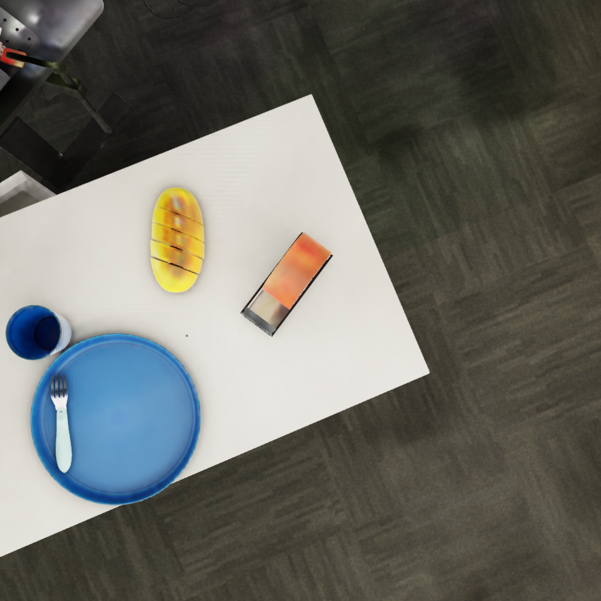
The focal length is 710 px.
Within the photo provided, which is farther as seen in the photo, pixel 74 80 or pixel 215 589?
pixel 215 589

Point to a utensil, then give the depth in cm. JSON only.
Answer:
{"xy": [61, 432], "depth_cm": 102.2}

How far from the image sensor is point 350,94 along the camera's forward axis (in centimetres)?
215.9

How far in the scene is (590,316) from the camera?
2.15 m

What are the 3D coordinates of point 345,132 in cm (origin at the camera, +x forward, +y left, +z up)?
(215.1, -13.7, 51.2)

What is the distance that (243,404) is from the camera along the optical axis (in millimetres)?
1048

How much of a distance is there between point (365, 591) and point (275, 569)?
27.2 cm

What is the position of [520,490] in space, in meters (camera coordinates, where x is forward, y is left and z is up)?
(2.110, -0.656, -0.569)

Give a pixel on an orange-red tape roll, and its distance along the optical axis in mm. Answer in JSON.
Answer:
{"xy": [287, 276], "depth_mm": 947}

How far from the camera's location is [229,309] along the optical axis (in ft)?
3.46

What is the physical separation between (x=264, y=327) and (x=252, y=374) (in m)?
0.09

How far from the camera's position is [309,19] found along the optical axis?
216.7 cm

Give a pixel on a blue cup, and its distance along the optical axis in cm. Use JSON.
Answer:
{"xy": [34, 326], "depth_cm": 103.5}

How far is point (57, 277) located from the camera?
1048 mm

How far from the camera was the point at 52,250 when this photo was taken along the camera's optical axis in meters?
1.05

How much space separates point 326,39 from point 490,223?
756 mm

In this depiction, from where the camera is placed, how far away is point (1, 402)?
1.03 metres

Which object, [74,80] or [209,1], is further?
[209,1]

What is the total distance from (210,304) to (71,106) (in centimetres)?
133.8
